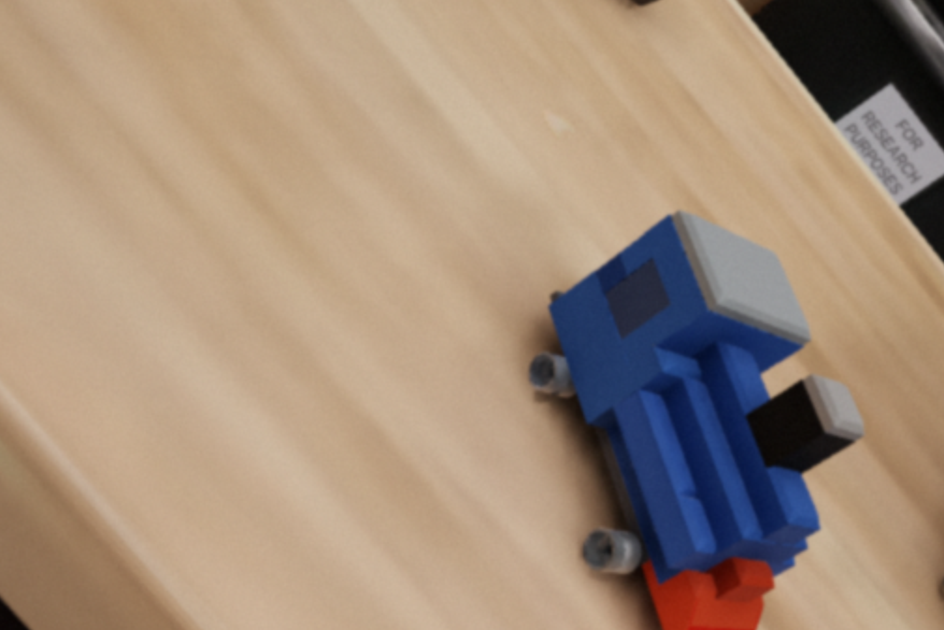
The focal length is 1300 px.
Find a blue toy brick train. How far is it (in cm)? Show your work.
Pixel: (690, 451)
Opposite edges: (603, 264), (773, 581)
Apparent span = sqrt((773 - 603)^2 + (581 - 264)^2) = 360 px
Real span: about 9.9 cm
Distance from the camera = focal length * real span / apparent span = 1300 * 9.9 / 360 = 35.8 cm
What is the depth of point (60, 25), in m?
0.311
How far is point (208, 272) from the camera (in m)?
0.301
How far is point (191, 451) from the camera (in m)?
0.268
